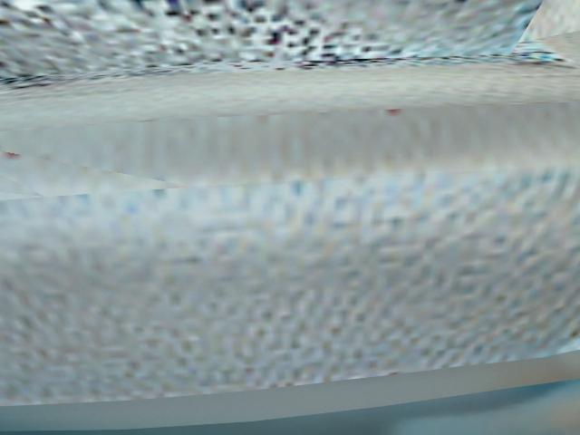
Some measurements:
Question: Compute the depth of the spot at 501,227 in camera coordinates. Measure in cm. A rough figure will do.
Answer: 2 centimeters

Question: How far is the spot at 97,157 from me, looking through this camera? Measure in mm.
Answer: 20 millimeters

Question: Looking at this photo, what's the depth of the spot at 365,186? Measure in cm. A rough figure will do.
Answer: 2 centimeters

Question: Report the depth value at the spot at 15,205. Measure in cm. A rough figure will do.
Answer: 2 centimeters

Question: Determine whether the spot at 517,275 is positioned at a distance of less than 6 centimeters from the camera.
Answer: Yes

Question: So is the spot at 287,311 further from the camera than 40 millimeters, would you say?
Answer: No

